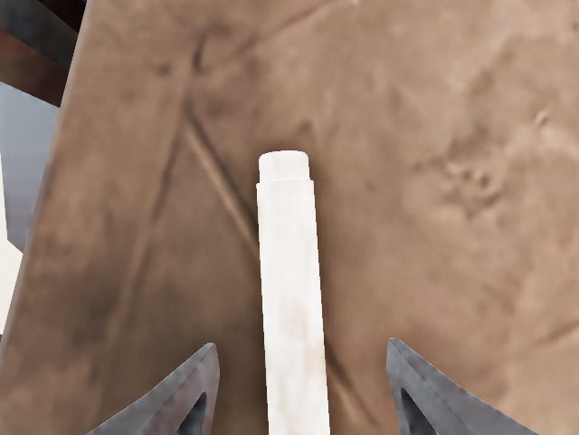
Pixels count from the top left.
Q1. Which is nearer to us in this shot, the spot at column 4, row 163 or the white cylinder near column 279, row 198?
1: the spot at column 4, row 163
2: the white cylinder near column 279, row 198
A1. 2

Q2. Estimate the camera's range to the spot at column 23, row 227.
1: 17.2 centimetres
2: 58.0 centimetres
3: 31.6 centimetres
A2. 2

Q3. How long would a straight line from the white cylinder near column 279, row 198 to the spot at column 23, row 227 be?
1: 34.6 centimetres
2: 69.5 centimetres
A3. 2

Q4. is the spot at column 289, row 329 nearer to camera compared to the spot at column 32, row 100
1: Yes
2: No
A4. 1

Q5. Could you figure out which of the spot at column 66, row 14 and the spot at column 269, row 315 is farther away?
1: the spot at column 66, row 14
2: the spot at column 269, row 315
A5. 1

